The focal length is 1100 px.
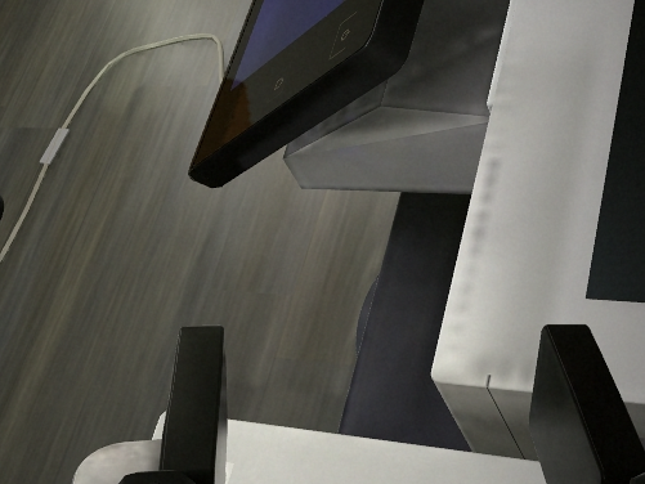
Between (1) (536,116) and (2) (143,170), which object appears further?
(2) (143,170)

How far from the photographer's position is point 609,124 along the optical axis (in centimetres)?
44.2

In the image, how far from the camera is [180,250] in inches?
72.48

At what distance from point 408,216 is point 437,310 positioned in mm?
78

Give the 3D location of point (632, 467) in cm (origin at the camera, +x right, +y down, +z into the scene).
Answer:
(4.1, 3.0, 14.7)

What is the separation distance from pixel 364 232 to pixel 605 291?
1.334 meters

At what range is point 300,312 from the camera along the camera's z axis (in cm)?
169.3

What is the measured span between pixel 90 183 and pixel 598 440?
191.1 cm

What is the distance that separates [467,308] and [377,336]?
233 mm

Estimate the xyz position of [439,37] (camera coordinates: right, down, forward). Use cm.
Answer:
(5.7, -9.9, 53.6)

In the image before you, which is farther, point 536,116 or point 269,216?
point 269,216

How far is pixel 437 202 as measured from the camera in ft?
2.234

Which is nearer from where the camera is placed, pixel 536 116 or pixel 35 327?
pixel 536 116

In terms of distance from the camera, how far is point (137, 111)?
6.777ft

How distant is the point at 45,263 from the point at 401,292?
1.381 m

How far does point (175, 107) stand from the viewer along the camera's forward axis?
203.6cm

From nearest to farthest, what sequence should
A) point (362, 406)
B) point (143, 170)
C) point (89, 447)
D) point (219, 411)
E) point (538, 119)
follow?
point (219, 411), point (538, 119), point (362, 406), point (89, 447), point (143, 170)

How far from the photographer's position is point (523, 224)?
43.1cm

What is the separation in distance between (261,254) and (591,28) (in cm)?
133.0

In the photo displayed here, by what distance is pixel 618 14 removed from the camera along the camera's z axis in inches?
18.53

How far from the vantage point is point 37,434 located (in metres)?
1.730

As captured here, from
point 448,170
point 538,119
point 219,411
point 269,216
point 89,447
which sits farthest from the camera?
point 269,216

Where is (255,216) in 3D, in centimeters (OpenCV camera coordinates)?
(-11.2, -4.2, 182.7)
